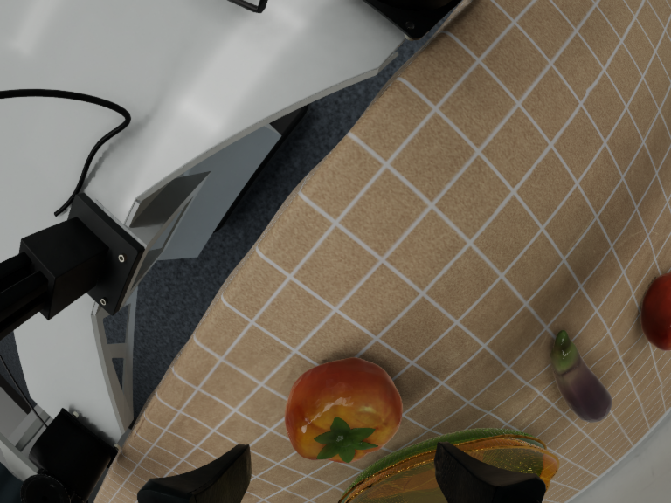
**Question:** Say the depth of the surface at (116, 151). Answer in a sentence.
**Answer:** I'd say 0.179 metres.

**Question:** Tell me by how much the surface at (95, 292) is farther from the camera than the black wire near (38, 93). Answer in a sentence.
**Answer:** My estimate is 0.106 metres.

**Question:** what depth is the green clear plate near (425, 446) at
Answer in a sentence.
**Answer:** It's about 0.231 metres away.

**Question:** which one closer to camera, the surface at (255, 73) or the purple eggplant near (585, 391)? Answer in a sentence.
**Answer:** The surface at (255, 73) sits closer.

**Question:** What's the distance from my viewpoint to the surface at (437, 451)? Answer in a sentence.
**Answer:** It's 0.141 metres away.

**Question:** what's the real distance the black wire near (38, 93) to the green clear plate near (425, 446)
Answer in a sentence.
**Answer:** It comes to 0.376 metres.

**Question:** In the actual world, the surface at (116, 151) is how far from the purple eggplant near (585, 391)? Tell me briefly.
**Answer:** 0.442 metres or so.

